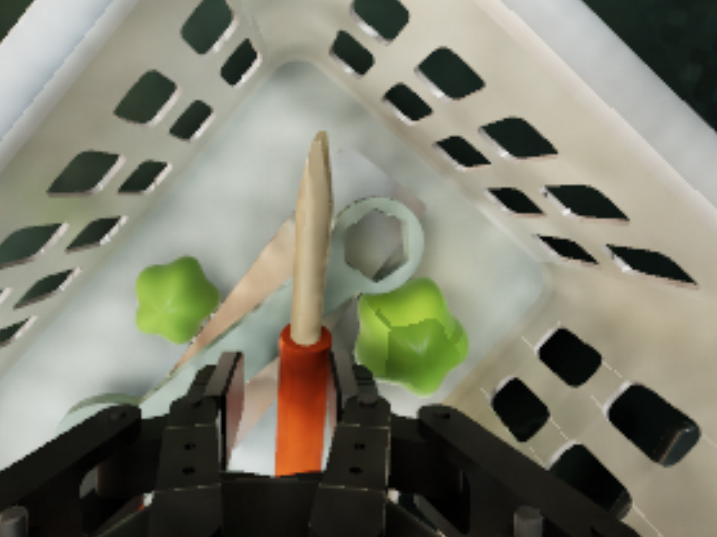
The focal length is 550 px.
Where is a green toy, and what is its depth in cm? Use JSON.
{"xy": [402, 343], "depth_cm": 19.7}
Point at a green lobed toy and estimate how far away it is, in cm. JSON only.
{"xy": [173, 304], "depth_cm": 20.2}
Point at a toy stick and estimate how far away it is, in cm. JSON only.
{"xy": [301, 381], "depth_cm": 19.3}
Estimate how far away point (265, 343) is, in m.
0.209
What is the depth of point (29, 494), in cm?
11.0
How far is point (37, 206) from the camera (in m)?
0.136
